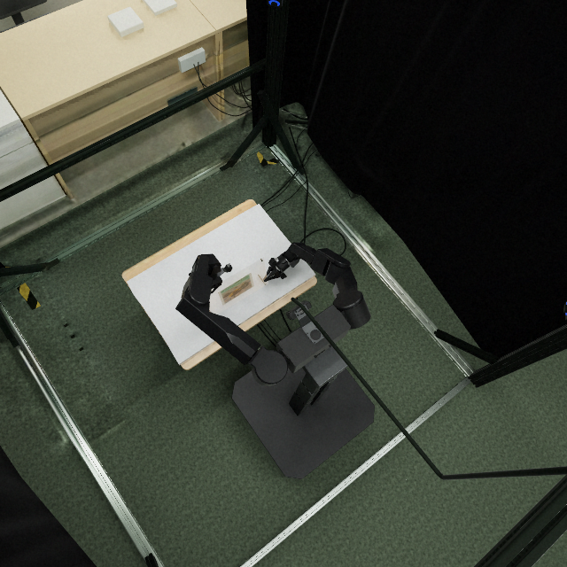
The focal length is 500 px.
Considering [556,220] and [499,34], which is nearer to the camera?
[499,34]

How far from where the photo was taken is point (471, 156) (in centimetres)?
228.3

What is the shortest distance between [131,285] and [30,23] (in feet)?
5.532

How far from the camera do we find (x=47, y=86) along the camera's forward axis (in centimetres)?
267.4

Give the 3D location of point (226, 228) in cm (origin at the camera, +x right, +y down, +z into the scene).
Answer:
(-29.9, -29.0, 260.8)

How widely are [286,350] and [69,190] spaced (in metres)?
2.290

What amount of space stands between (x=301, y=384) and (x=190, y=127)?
2279mm

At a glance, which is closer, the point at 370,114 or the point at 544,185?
the point at 544,185

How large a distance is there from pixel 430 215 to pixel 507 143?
0.837 m

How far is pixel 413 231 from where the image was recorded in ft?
10.387

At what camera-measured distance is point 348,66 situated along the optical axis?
269.2cm

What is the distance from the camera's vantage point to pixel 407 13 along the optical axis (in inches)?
81.36

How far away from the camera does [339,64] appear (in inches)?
108.07

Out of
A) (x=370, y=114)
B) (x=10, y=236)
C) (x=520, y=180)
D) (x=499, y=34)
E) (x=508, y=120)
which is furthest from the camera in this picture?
(x=10, y=236)

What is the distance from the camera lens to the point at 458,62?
201.2 cm

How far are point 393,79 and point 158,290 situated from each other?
154.0 centimetres

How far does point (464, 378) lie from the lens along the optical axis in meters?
3.009

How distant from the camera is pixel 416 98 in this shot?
93.71 inches

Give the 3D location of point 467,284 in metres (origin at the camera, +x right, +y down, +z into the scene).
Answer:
(1.068, 0.008, 2.898)

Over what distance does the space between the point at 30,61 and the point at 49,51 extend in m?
0.116

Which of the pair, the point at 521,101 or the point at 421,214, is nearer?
the point at 521,101

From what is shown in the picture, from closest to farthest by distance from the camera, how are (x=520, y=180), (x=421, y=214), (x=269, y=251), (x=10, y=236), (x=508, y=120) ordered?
1. (x=508, y=120)
2. (x=520, y=180)
3. (x=269, y=251)
4. (x=421, y=214)
5. (x=10, y=236)

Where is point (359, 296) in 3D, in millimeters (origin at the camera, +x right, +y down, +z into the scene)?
(287, 49, 1890)
